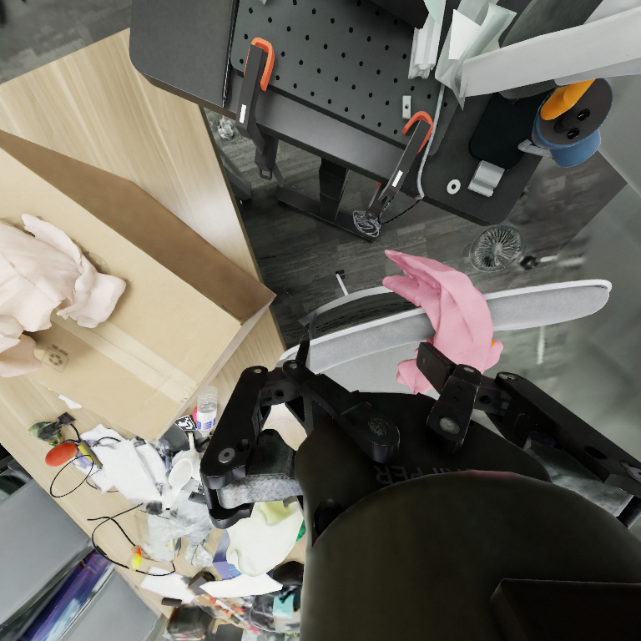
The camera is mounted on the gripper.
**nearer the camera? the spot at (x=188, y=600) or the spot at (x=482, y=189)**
spot at (x=482, y=189)

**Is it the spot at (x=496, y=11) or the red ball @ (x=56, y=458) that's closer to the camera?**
spot at (x=496, y=11)

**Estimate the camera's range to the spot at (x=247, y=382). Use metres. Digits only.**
0.097

